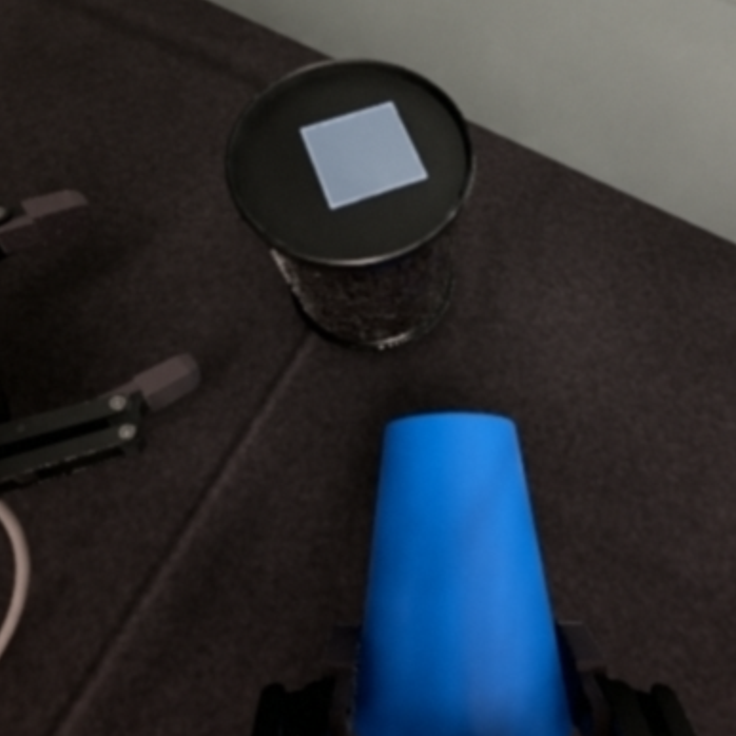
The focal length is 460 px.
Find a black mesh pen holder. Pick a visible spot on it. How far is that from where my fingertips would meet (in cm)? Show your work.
Where the fingertips would meet: at (457, 646), depth ≈ 14.1 cm
Black mesh pen holder: at (360, 181), depth ≈ 15.7 cm
Forward = object depth - fingertip depth = 15.7 - 14.1 = 1.6 cm
Right of the fingertips ≈ -3.2 cm
Down from the fingertips ≈ -14.6 cm
Distance = √(forward² + right² + down²) = √(1.6² + (-3.2)² + (-14.6)²) = 15.0 cm
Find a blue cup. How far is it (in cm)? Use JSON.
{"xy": [476, 613], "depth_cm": 11.8}
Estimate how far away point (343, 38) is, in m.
0.67
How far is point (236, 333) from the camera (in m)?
0.24
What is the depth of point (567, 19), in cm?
47.4
